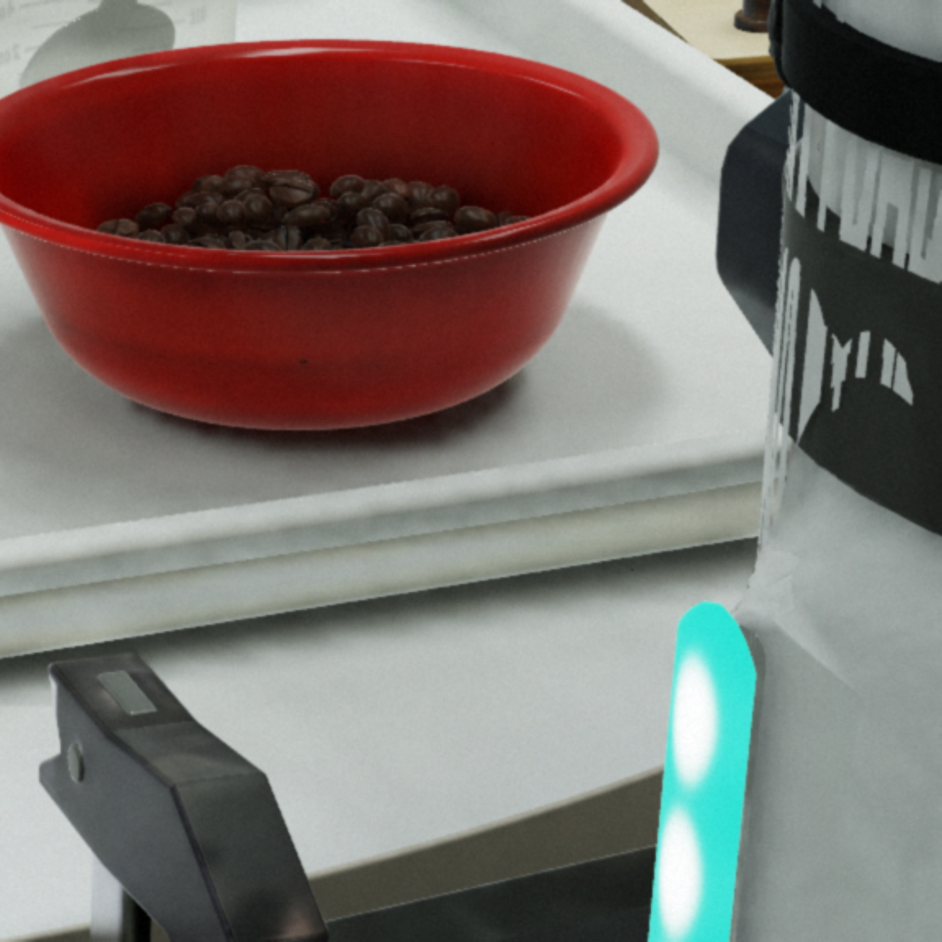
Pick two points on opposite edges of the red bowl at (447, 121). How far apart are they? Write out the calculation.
True size ≈ 13.3 cm
Opposite edges: (5, 234), (598, 234)
Size in the image = 598 − 5 = 593 px
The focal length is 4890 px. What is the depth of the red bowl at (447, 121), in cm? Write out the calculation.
Depth = focal length × true size ÷ size in the image = 4890 × 13.3 ÷ 593 = 109.7 cm
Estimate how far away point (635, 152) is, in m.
1.113
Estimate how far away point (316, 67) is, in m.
1.194
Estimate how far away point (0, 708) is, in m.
0.982
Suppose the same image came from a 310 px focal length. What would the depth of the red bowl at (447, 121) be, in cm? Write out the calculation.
Depth = focal length × true size ÷ size in the image = 310 × 13.3 ÷ 593 = 7.0 cm
